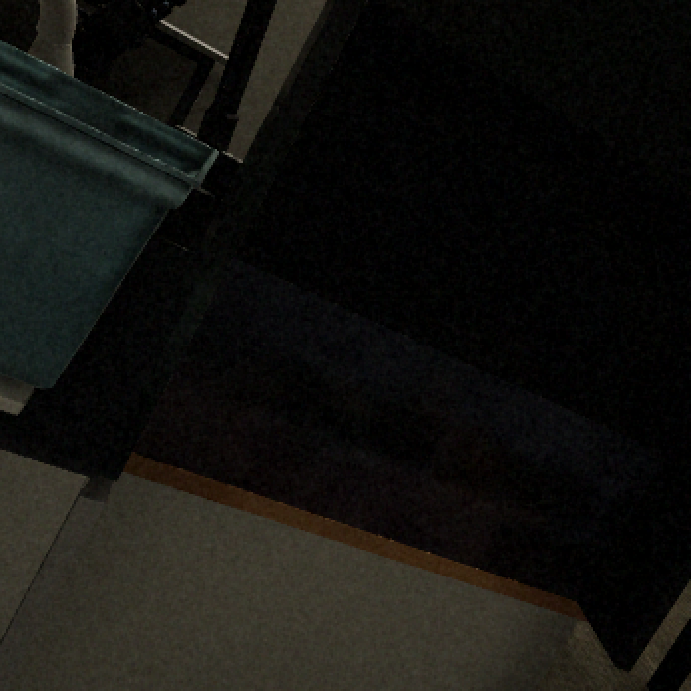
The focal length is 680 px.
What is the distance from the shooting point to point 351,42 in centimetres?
32.5

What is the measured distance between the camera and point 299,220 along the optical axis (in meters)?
0.359

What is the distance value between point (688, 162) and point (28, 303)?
315 millimetres

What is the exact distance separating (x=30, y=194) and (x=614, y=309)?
31.6cm

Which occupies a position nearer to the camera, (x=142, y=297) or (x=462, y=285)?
(x=142, y=297)

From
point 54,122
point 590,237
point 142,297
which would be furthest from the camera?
point 590,237

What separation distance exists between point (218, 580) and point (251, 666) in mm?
70

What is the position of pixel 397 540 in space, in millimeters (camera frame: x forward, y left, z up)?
(457, -37, -119)

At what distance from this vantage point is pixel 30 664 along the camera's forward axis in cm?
45.6

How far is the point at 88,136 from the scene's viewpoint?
0.271 metres

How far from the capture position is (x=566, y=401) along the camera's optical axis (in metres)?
0.424

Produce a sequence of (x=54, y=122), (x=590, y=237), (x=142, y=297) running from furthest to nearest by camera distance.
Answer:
(x=590, y=237) > (x=142, y=297) > (x=54, y=122)

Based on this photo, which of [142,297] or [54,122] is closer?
[54,122]

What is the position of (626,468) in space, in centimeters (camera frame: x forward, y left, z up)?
(46.0, -19.4, -8.1)

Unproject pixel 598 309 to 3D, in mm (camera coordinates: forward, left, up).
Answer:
(401, -156, 24)

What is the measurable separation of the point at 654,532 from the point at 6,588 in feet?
1.242

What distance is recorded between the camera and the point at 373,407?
418 mm

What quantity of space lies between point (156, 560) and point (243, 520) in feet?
0.176

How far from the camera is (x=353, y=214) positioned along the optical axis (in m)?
0.361

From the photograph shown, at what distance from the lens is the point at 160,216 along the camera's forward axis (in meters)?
0.293

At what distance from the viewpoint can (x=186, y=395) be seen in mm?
400

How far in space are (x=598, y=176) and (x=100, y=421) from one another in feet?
0.969
